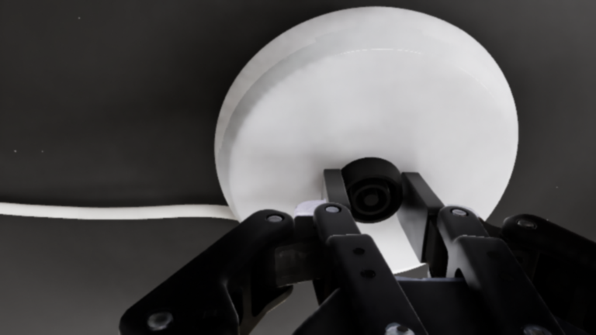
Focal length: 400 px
1. What distance is the white power cord at (182, 210) from the camera at? No need to be exact.
About 8 in.
2. Compared with point (171, 201), is point (133, 44) closer to the camera? (Y/N)
Y.
3. How far is point (75, 144) beyond point (479, 171) as seen from the camera? No need to be exact.
About 2 in.
4. Point (178, 205) and point (292, 33): which is further from the camera?
Point (178, 205).
5. Compute the norm of the vector from the white power cord at (182, 210) to point (133, 44). No need to be exact.
About 3 in.
6. Say how far point (178, 205) is from point (292, 33). No need to be exact.
About 4 in.
7. Point (479, 171) is how far from point (68, 166)? No need to be exact.
About 9 in.
